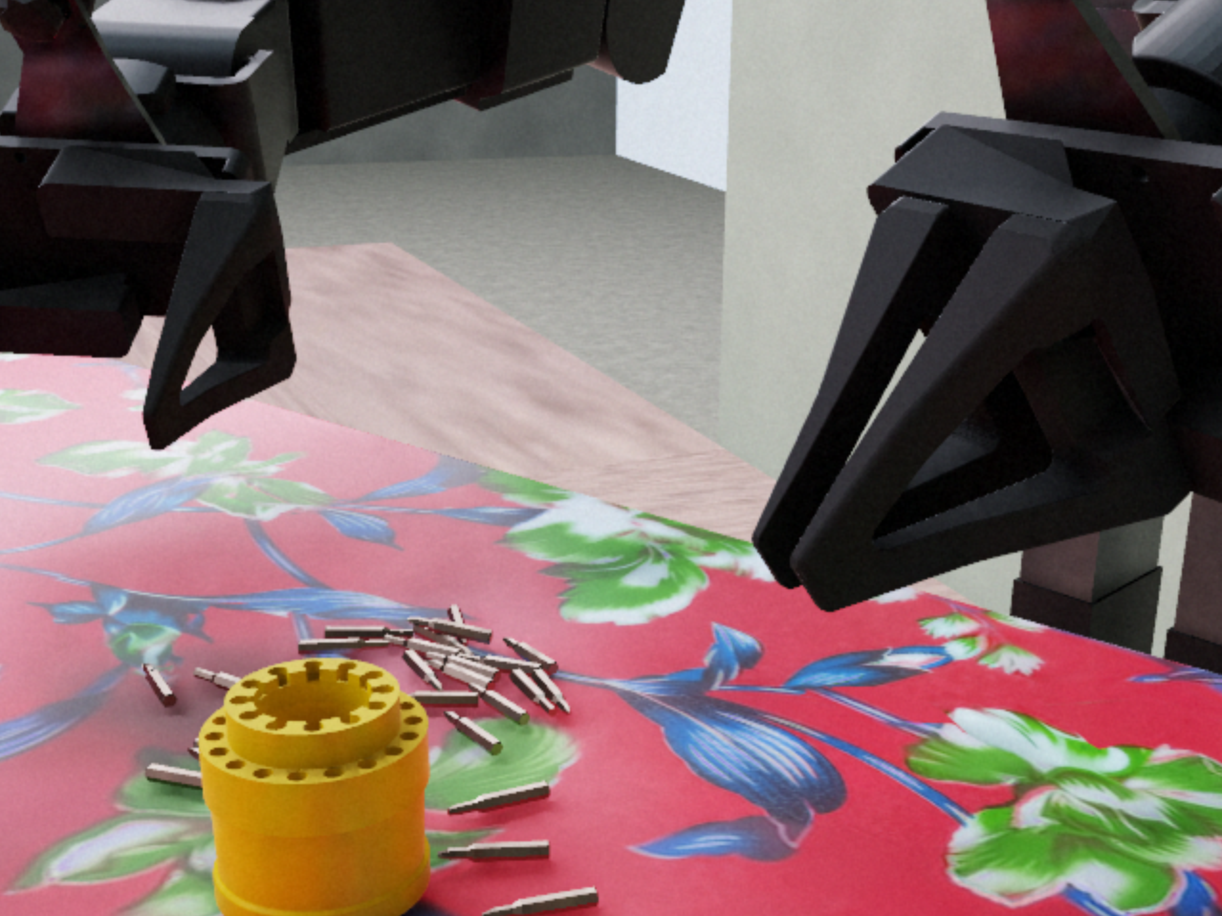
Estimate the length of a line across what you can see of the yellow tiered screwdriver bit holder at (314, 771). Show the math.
Real size ≈ 4.7 cm
Edge pixels: (207, 805), (424, 794)
Apparent size = √((424 - 207)² + (805 - 794)²) = 217 px
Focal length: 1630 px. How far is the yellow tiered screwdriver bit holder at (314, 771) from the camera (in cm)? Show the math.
Depth = focal length × real size / apparent size = 1630 × 4.7 / 217 = 35.3 cm
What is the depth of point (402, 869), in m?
0.370
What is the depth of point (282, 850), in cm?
35.3
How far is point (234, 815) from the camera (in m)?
0.353
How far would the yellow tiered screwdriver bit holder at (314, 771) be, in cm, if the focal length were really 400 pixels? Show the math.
Depth = focal length × real size / apparent size = 400 × 4.7 / 217 = 8.7 cm
